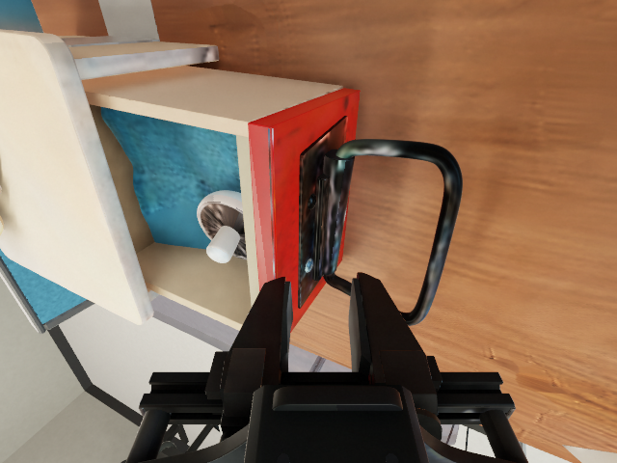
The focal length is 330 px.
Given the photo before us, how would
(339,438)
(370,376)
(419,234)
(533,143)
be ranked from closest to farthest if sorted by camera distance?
(339,438) → (370,376) → (533,143) → (419,234)

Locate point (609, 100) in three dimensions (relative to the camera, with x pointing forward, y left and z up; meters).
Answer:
(0.134, -0.121, 0.052)

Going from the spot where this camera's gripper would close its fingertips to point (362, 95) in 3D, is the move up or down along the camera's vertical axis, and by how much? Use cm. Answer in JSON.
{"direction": "up", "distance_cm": 9.6}

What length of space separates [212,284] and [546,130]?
0.190 meters

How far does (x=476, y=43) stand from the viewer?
0.476ft

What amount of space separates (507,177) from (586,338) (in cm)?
10.4

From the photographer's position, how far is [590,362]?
0.191 m

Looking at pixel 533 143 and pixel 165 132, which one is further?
pixel 165 132

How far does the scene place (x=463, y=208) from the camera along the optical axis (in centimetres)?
18.2

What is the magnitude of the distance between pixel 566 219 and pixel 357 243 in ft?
0.371

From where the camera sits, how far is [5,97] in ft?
0.488

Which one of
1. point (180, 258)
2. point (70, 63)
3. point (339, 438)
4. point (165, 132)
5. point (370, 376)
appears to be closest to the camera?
point (339, 438)

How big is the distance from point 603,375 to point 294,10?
26.5 cm

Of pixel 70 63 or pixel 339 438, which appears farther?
pixel 70 63

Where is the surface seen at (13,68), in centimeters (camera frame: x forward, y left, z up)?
(13.5, 11.9, 6.6)

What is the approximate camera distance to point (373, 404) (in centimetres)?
5.5

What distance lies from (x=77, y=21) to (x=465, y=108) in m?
0.274

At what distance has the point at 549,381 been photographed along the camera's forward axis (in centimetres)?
21.0

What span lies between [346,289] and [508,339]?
0.362 ft

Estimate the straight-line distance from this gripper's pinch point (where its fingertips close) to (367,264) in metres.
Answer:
0.107

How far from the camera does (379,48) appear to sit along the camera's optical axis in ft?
0.535

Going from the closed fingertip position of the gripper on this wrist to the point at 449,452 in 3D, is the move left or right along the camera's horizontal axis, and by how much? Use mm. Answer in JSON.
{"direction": "right", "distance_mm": 24}

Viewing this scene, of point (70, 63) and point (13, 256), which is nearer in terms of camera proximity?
point (70, 63)

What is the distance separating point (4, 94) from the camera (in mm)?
148

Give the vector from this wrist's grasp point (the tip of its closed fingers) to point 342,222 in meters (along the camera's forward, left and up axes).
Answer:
(0.040, -0.013, 0.028)

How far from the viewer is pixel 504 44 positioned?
14.1 cm

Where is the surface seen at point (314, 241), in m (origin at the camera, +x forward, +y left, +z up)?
(0.171, -0.003, -0.005)
